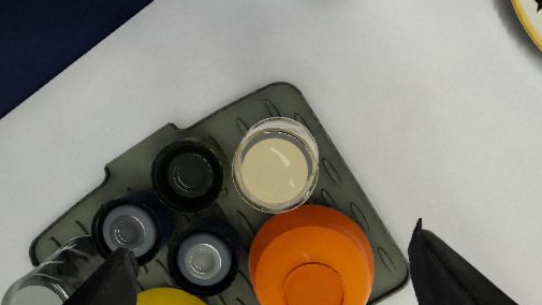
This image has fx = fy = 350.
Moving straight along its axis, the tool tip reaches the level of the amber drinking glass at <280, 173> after 125 mm.
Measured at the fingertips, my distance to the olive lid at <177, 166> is 225 mm.
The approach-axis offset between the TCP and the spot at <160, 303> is 110 mm.
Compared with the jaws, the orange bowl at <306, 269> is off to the right.
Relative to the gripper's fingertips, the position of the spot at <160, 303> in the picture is lower.
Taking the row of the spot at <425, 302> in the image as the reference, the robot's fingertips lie above it.
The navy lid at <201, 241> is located 221 mm from the end effector's fingertips.
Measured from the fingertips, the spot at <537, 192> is 325 mm away.
